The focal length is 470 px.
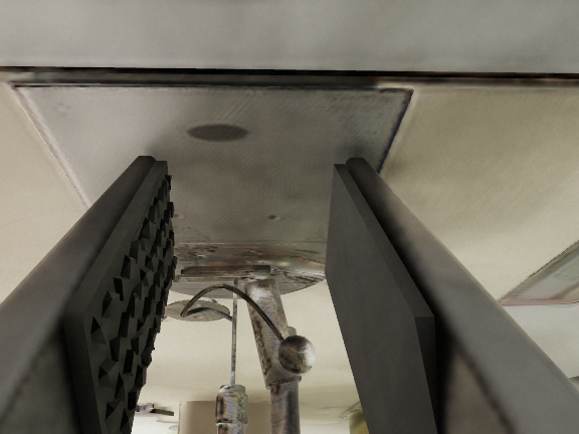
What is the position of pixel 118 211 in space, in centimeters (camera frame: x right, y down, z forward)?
(-2.4, -0.1, 6.4)

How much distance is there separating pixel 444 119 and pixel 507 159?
20mm

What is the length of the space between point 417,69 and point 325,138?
20 mm

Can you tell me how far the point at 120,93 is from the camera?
75mm

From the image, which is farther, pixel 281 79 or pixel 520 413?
pixel 281 79

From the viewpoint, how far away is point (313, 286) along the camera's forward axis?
15.2 centimetres

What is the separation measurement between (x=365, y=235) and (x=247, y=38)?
1.31 inches

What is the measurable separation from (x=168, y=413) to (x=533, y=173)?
0.37 metres

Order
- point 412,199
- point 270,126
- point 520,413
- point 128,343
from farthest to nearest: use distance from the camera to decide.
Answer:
point 412,199, point 270,126, point 128,343, point 520,413

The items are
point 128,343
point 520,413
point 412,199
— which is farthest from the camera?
point 412,199

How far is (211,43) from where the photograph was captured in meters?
0.07

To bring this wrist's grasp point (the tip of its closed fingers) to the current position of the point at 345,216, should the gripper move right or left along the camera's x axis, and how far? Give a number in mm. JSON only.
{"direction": "right", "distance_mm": 17}

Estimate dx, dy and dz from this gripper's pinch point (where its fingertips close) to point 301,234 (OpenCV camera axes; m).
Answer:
(0.011, 0.004, 0.026)

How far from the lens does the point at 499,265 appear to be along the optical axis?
0.462 feet

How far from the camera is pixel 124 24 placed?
0.07m

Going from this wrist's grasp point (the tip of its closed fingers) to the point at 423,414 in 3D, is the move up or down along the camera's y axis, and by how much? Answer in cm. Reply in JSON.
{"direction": "down", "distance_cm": 1.9}

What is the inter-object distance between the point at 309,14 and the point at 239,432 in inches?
3.56

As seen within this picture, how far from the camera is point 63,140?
8.4 cm

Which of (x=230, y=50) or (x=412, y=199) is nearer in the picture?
(x=230, y=50)

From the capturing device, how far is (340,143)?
8.8cm

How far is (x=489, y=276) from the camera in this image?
0.15m

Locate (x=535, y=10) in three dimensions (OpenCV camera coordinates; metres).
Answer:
(0.034, -0.028, 0.067)

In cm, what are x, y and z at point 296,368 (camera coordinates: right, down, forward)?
(0.1, 3.5, 11.0)

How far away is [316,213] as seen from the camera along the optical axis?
0.11 metres

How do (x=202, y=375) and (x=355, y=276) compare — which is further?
(x=202, y=375)

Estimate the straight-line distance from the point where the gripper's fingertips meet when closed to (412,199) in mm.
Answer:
38
